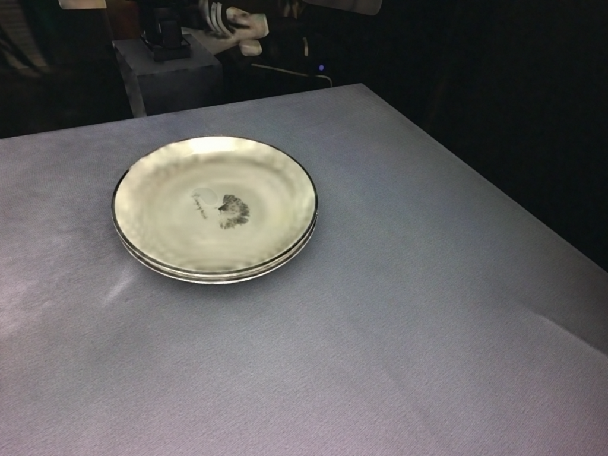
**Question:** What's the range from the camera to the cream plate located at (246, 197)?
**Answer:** Approx. 33.3 cm.

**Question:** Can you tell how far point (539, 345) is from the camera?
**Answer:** Approx. 28.0 cm.

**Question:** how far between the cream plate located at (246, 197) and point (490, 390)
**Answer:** Approx. 26.5 cm.

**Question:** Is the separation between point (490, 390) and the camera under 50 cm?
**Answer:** Yep.

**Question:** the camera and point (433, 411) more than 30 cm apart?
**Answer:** Nope.

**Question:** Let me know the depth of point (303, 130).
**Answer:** Approx. 45.6 cm.

